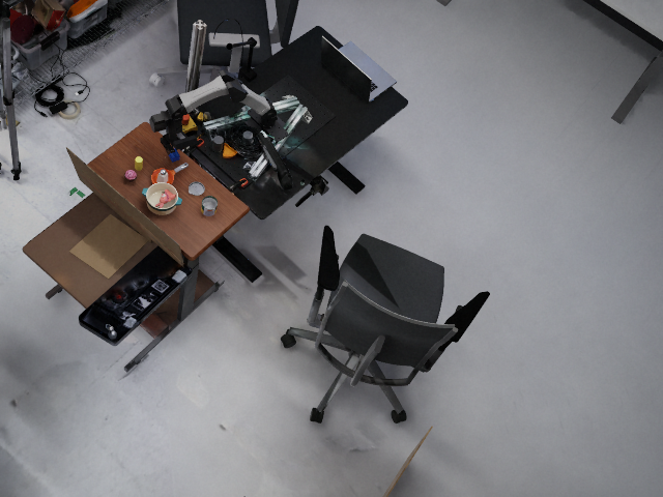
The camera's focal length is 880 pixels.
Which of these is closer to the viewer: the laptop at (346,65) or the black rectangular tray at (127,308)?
black rectangular tray
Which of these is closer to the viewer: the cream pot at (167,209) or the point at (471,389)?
cream pot at (167,209)
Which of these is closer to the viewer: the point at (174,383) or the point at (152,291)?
point at (152,291)
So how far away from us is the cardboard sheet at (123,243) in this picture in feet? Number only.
11.7
